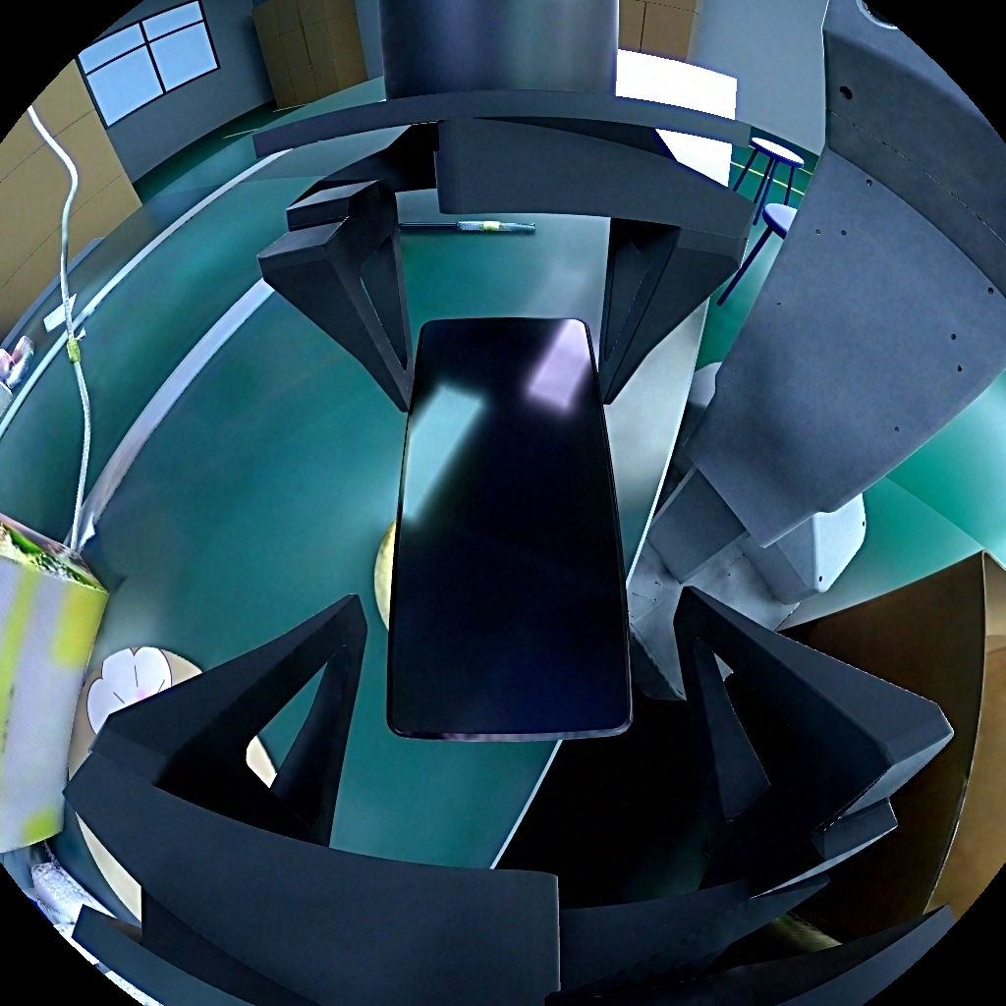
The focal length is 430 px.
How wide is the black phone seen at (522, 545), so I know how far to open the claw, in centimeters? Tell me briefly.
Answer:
Best guess: 7.0 cm.
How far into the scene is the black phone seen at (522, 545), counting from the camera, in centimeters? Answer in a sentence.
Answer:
It's about 12.6 cm away.
